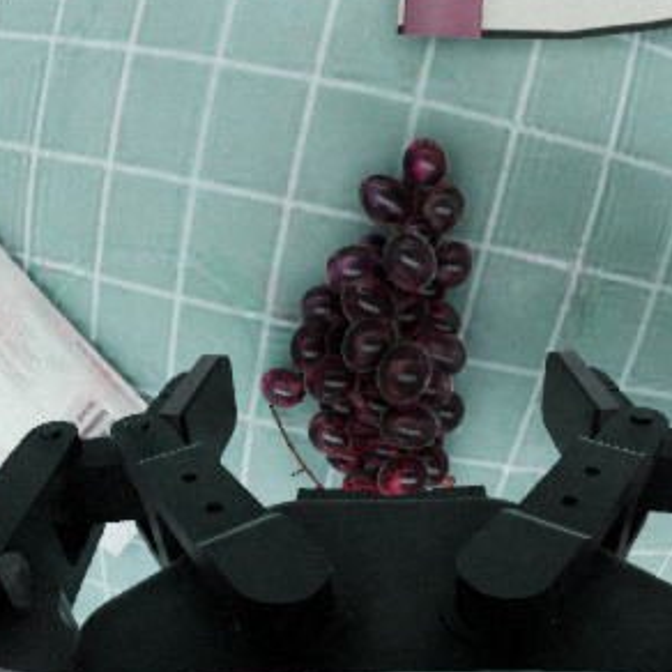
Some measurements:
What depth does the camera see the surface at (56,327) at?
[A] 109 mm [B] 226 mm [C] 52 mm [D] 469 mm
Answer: B
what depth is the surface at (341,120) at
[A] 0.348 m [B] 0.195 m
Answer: B
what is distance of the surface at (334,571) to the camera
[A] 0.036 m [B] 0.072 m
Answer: B
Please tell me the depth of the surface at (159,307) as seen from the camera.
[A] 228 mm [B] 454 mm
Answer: A
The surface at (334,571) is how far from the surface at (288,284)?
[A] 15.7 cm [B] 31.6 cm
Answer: A
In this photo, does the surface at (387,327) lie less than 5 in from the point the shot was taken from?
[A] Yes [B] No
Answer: B
